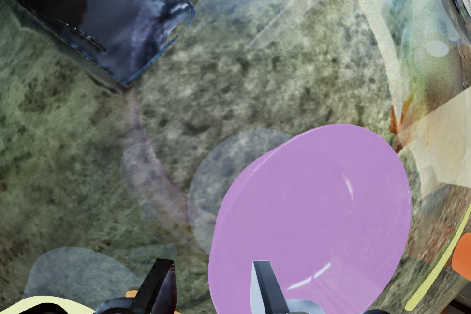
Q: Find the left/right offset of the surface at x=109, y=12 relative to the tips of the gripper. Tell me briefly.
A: 0.060 meters left, approximately.
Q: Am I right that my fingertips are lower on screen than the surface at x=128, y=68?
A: Yes.
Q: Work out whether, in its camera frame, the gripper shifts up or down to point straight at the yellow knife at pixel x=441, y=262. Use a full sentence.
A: Shift down, then it points at the yellow knife at pixel x=441, y=262.
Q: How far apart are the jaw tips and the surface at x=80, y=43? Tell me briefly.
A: It measures 0.137 meters.
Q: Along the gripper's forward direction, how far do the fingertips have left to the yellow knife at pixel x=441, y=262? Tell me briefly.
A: About 0.098 meters.
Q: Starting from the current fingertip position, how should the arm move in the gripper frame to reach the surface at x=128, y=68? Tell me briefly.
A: Shift 0.046 meters left, 0.096 meters up and 0.029 meters forward.
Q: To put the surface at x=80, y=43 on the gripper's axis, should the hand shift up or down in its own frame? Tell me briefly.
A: Shift up.
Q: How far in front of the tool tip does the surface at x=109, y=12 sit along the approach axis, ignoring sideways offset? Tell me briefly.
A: Close to 0.025 meters.
